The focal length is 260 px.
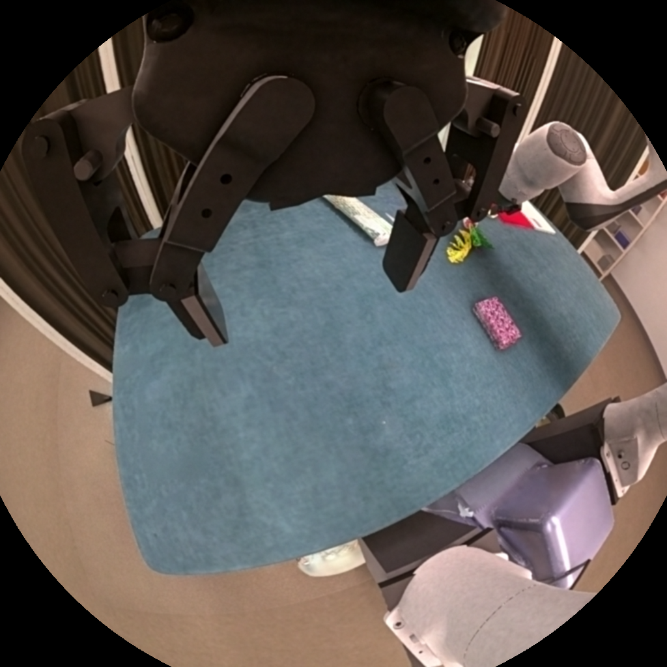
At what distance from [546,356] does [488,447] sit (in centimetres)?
24.3

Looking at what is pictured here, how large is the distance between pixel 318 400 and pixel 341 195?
0.290 meters

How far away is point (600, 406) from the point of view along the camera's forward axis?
0.349 meters

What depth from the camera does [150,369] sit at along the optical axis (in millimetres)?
322

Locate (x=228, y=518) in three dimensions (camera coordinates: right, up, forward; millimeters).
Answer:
(-128, -226, 237)

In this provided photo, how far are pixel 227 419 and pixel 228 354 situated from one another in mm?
95

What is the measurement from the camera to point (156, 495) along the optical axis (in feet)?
0.769

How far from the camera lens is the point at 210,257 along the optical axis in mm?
440

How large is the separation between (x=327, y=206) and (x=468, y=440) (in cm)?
54.1

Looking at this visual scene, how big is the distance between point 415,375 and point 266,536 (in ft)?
0.965

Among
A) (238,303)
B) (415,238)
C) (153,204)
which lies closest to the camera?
(415,238)

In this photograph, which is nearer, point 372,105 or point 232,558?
point 372,105

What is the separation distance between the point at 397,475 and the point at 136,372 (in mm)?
409

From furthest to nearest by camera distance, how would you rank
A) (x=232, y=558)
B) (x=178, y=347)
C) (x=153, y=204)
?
(x=153, y=204) > (x=178, y=347) > (x=232, y=558)

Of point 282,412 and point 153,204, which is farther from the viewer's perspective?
point 153,204

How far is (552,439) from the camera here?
0.426 meters

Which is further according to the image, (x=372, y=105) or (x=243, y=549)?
(x=243, y=549)

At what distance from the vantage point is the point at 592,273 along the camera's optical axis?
22.38 inches

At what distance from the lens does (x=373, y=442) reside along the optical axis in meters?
0.300

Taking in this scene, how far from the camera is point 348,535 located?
0.784ft

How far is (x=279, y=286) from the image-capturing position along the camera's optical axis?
1.350 feet

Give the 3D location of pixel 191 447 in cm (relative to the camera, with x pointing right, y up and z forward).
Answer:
(-18.7, -15.0, 27.6)

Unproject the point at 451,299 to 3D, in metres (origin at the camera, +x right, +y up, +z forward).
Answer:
(0.212, 0.062, 0.426)
